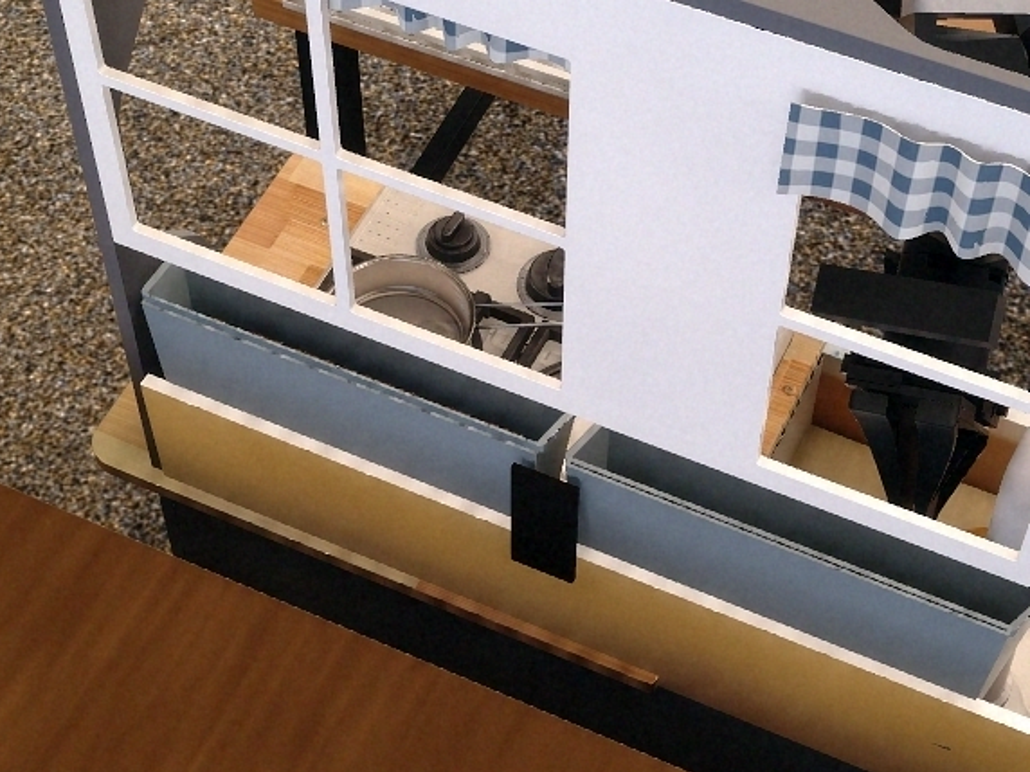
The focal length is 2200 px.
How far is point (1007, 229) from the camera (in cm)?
86.1
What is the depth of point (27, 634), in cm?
111.9
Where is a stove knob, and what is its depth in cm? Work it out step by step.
Pixel: (445, 247)
Endpoints: (428, 252), (475, 228)
Span in pixels = √((475 - 428)² + (252 - 228)²) = 53 px
True span ≈ 3.4 cm
Distance from the camera = focal length × true span / span in pixels = 2200 × 3.4 / 53 = 141.1 cm
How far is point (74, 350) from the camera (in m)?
2.084
